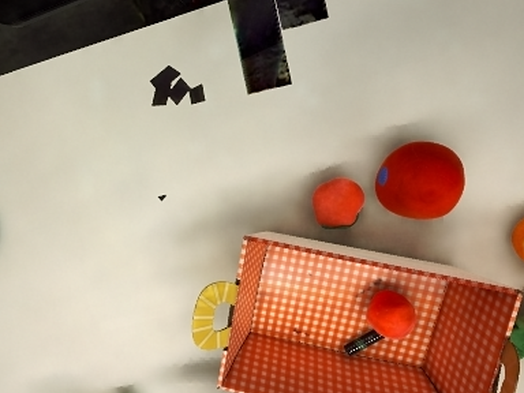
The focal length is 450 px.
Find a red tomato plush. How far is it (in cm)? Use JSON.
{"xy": [412, 182], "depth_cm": 43.1}
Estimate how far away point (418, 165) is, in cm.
43.0
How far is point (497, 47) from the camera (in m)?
0.457
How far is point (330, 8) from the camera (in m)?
0.477
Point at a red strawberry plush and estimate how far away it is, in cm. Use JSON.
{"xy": [333, 205], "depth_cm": 47.7}
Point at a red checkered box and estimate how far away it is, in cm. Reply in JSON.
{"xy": [277, 321], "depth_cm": 55.3}
